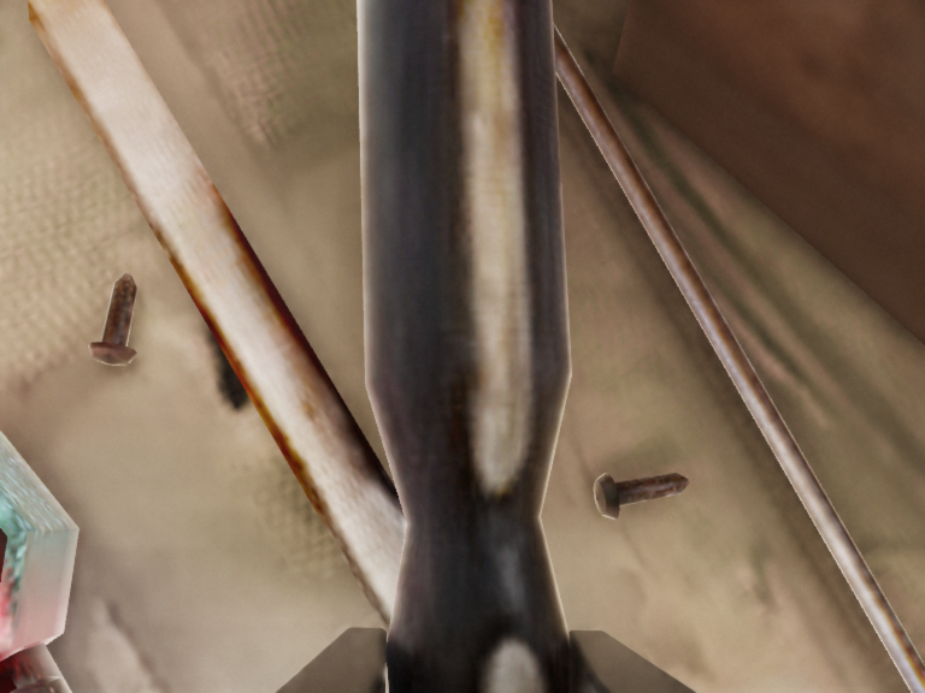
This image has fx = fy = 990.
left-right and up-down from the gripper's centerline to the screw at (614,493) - right 2.6 cm and up 0.2 cm
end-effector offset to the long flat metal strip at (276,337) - left 2.6 cm, up 2.4 cm and forward 6.3 cm
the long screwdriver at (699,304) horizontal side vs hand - right
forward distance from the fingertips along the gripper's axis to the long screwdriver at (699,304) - 5.4 cm
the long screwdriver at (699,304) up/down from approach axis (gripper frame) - up 3.0 cm
